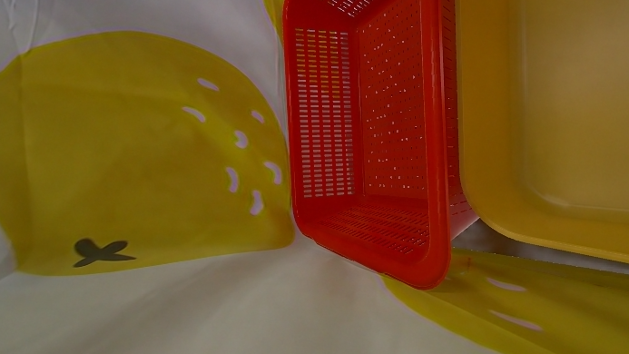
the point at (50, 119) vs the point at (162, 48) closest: the point at (50, 119)
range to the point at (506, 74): 0.222 m
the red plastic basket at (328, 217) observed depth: 0.386 m
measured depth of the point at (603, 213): 0.181 m
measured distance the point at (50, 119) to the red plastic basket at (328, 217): 0.331 m
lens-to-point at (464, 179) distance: 0.207 m
